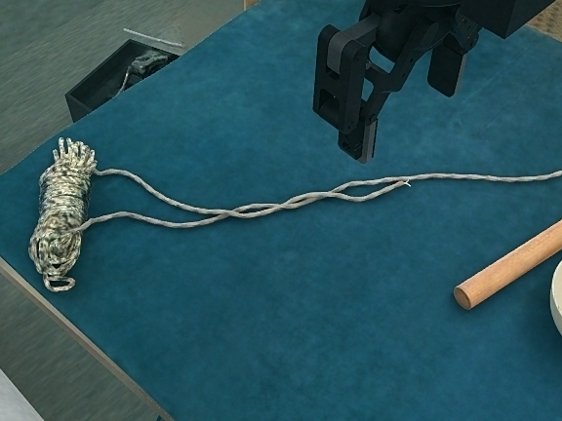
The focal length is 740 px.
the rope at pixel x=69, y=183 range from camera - 780 mm
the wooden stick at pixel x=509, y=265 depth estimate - 728 mm
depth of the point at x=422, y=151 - 860 mm
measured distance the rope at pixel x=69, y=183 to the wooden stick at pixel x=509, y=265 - 458 mm
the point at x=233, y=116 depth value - 898 mm
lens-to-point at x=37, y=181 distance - 834 mm
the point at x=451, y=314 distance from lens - 723 mm
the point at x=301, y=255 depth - 768 mm
